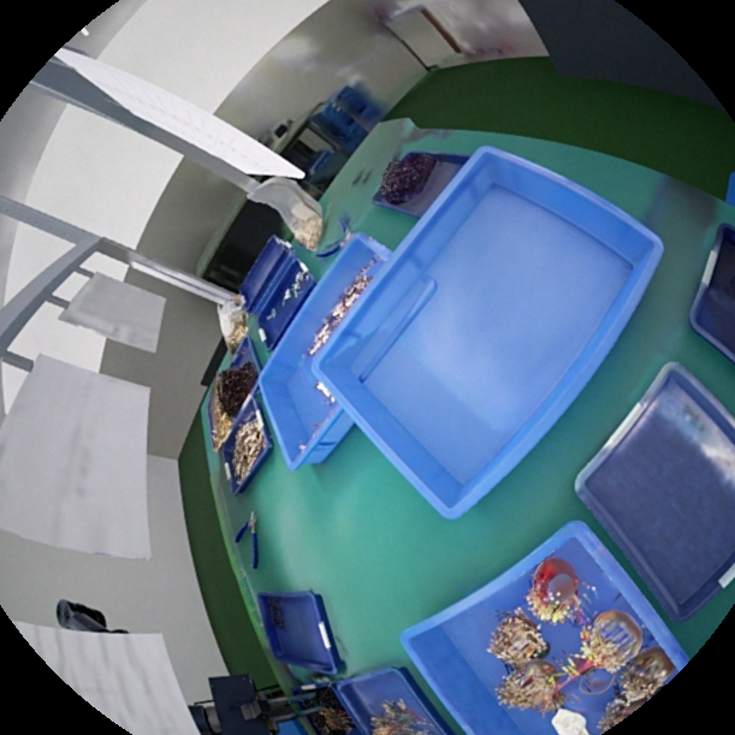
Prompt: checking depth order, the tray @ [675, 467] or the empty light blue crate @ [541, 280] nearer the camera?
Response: the tray

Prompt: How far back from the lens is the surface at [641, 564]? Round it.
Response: approximately 15 centimeters

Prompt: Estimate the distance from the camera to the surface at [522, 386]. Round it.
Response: approximately 31 centimeters

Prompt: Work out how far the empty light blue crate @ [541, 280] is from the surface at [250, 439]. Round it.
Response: approximately 67 centimeters

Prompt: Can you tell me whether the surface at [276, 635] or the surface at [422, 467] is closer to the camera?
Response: the surface at [422, 467]

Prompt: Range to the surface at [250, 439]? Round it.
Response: approximately 68 centimeters

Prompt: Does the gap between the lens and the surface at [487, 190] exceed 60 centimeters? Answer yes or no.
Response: no

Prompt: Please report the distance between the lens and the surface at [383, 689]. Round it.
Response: approximately 27 centimeters

